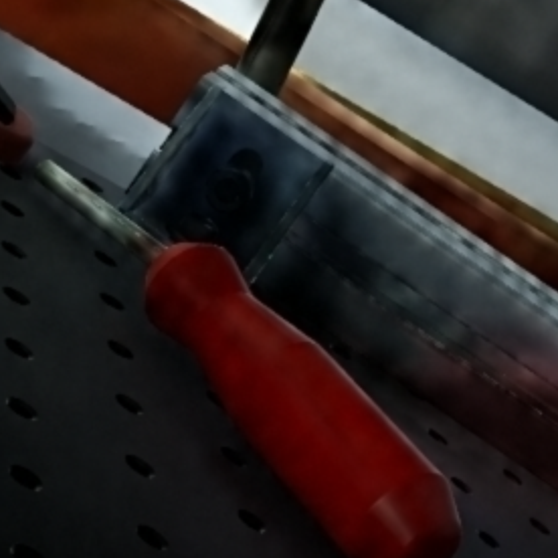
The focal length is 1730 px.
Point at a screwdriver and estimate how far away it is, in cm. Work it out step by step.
Position in the image: (259, 377)
Opposite edges: (214, 390), (287, 321)
Size in pixels = √((287 - 214)² + (390 - 321)²) = 100 px
Physical size ≈ 2.1 cm
Depth = focal length · physical size / size in pixels = 1730 · 2.1 / 100 = 36.3 cm
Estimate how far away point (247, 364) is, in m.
0.360
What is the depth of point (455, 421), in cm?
47.5
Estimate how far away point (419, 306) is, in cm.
48.0
